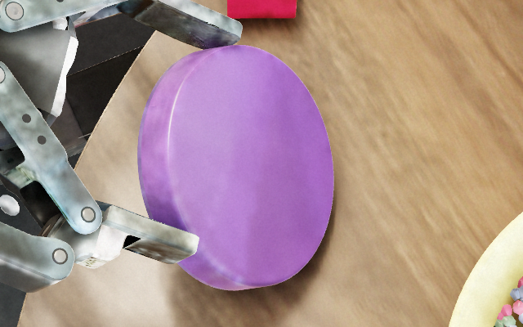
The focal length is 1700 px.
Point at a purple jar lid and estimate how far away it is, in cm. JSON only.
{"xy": [252, 199], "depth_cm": 64.3}
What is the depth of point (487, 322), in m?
0.630
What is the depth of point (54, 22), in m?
0.605
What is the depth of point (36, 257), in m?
0.576
